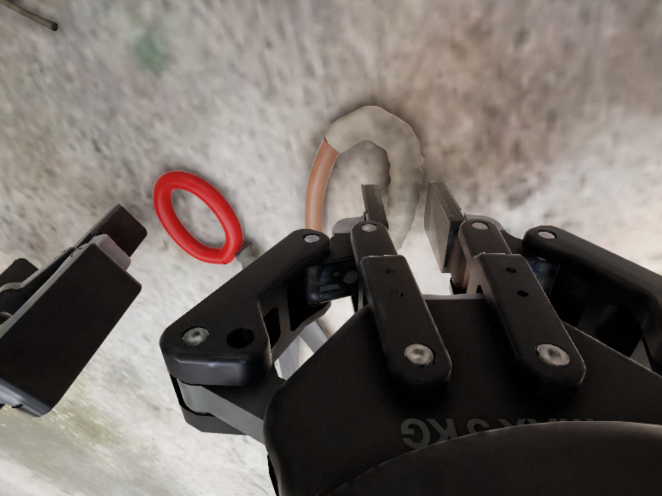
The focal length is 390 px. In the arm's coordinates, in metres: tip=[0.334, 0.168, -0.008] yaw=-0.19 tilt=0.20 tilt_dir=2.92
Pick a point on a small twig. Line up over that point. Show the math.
Small twig: pixel (9, 3)
Going straight down, the gripper lands at: (402, 194)
Offset right in the picture: about -0.170 m
Offset up in the picture: about 0.075 m
Picture right, in the arm's axes = (cos(yaw), sin(yaw)) = (cos(-0.19), sin(-0.19)) = (0.982, -0.189)
Picture up, in the arm's axes = (-sin(yaw), cos(yaw)) = (0.189, 0.982)
Move = offset right * picture right + offset up * picture up = -0.170 * (0.982, -0.189) + 0.075 * (0.189, 0.982) = (-0.153, 0.106) m
New position = tip + move = (0.334, 0.168) + (-0.153, 0.106) = (0.181, 0.274) m
Length of the move = sqrt((-0.153)^2 + 0.106^2) = 0.186 m
Lined up to begin with (within 0.02 m)? 0.186 >= 0.02, so no
